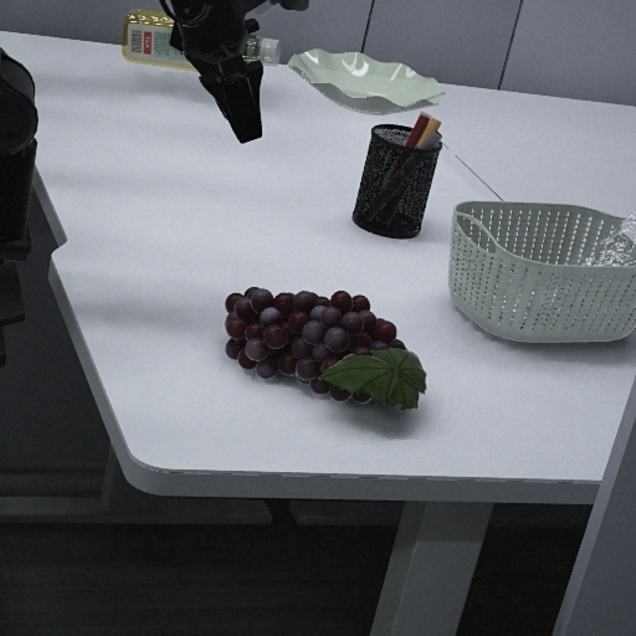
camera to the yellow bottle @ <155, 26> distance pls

roughly 2.14 m

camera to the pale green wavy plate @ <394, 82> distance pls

roughly 2.36 m

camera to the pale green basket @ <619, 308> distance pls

roughly 1.63 m

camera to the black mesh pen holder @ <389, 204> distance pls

roughly 1.80 m

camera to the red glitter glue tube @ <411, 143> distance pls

roughly 1.83 m

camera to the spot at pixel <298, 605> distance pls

roughly 2.45 m

